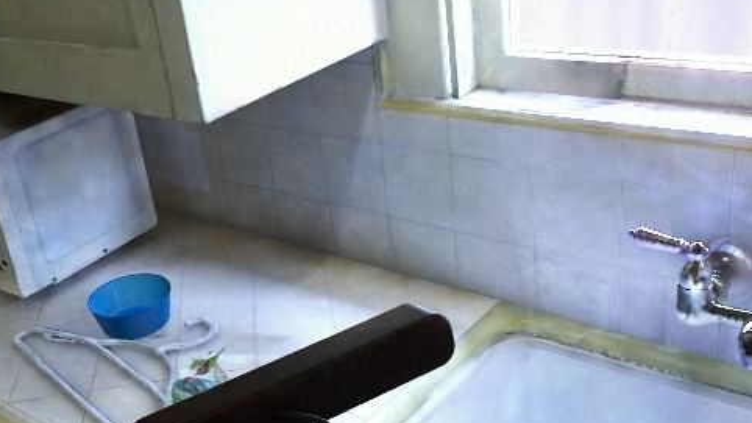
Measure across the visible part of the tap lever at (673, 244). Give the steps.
Actual size ≈ 8.3 cm
Opposite edges: (628, 233), (709, 253)
Apparent size = sqrt((709 - 628)^2 + (253 - 233)^2) = 83 px
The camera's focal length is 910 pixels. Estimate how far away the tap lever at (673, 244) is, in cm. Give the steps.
Depth = focal length * actual size / apparent size = 910 * 8.3 / 83 = 91.0 cm
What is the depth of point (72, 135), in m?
1.38
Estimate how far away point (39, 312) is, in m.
1.37
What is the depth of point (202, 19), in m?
0.92
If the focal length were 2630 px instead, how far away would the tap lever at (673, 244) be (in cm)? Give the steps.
Depth = focal length * actual size / apparent size = 2630 * 8.3 / 83 = 263.0 cm
